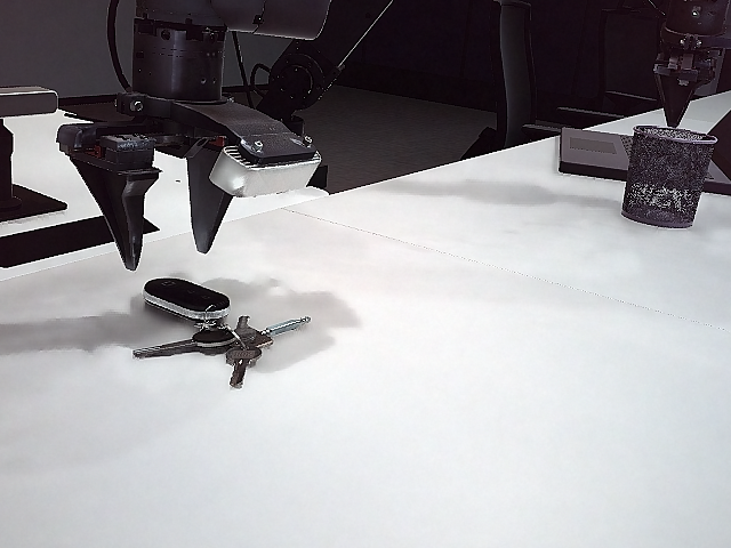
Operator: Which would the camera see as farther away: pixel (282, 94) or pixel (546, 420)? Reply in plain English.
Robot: The more distant is pixel (282, 94).
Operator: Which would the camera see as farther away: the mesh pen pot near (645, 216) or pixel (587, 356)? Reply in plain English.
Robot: The more distant is the mesh pen pot near (645, 216).
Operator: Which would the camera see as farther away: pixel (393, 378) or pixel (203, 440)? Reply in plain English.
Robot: The more distant is pixel (393, 378).
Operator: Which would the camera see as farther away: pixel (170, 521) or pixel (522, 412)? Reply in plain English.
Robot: The more distant is pixel (522, 412).
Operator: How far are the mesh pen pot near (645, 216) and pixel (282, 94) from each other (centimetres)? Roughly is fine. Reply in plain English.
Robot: Approximately 44 cm.
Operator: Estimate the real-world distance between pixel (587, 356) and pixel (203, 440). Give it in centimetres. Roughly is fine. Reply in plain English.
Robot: I get 28 cm.
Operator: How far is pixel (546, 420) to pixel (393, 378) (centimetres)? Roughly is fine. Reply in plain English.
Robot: Roughly 9 cm.
